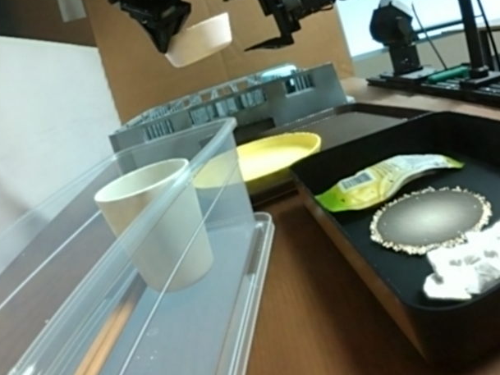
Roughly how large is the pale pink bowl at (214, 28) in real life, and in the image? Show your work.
True span ≈ 10.4 cm
Edge pixels: (166, 56), (229, 28)
Span in pixels = sqrt((229 - 166)^2 + (56 - 28)^2) = 69 px
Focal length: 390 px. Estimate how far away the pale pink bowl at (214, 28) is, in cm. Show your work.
Distance from the camera = focal length * true span / span in pixels = 390 * 10.4 / 69 = 58.8 cm
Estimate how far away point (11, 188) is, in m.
0.514
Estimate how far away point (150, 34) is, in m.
0.513
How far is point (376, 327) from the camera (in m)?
0.197
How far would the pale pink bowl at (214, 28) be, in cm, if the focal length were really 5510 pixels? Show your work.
Distance from the camera = focal length * true span / span in pixels = 5510 * 10.4 / 69 = 830.5 cm
